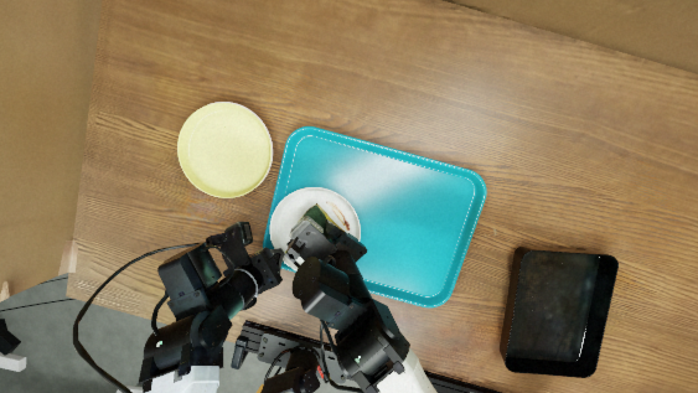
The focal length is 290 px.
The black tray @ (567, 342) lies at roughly 620 millimetres from the camera.
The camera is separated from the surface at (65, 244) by 629 millimetres.
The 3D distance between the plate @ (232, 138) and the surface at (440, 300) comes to 544 millimetres.
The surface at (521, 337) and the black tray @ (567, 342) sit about 98 millimetres from each other.
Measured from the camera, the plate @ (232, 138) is 575 millimetres away.
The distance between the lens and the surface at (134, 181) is 613 millimetres.
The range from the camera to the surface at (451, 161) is 571 millimetres.
